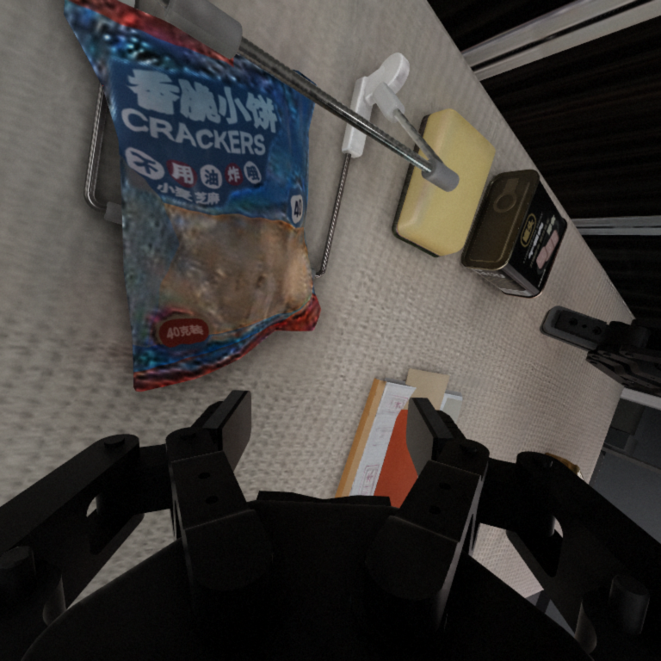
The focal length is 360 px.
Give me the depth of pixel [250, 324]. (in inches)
8.3 in
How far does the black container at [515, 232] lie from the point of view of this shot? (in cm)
31.9 cm
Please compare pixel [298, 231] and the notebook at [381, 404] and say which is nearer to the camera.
Pixel [298, 231]
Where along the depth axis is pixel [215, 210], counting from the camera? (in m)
0.172 m
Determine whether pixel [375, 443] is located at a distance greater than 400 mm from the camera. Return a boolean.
False
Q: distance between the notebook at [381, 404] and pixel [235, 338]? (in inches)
6.6 in
